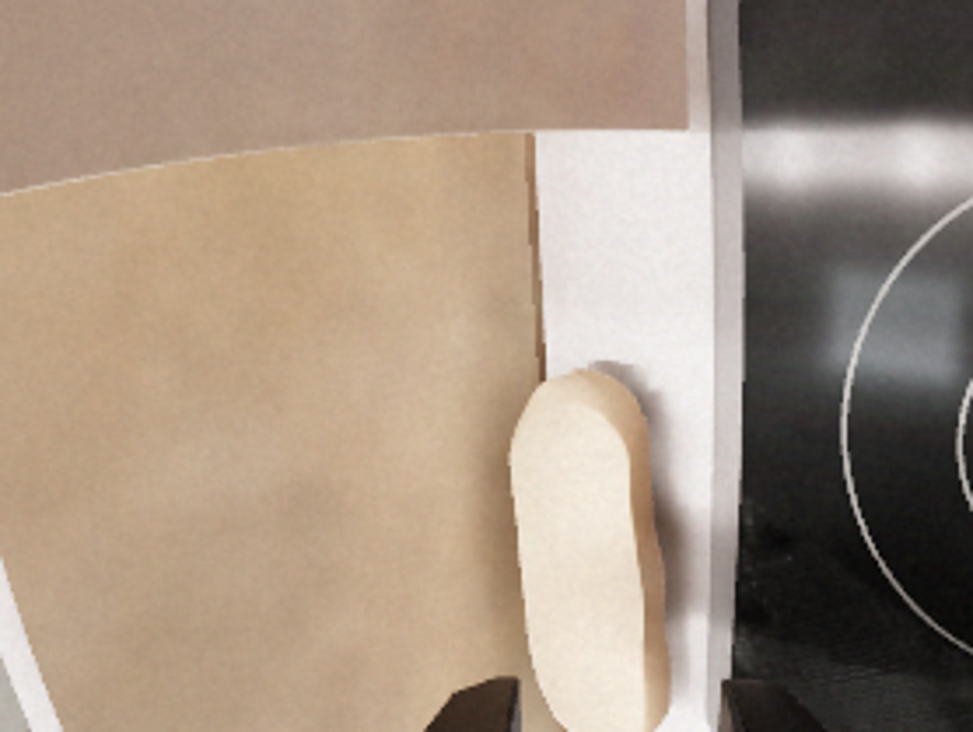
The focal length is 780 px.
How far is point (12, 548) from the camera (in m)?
0.085
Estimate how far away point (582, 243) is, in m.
0.174
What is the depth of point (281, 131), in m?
0.070
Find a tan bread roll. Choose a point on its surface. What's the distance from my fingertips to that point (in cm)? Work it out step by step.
Where the fingertips would meet: at (621, 729), depth: about 13.5 cm
Tan bread roll: at (572, 464), depth: about 16.6 cm
Ahead = object depth - fingertip depth = 16.6 - 13.5 = 3.1 cm
Right of the fingertips: about -1.0 cm
Down from the fingertips: about -4.7 cm
Straight-line distance = sqrt(ahead^2 + right^2 + down^2) = sqrt(3.1^2 + (-1.0)^2 + (-4.7)^2) = 5.7 cm
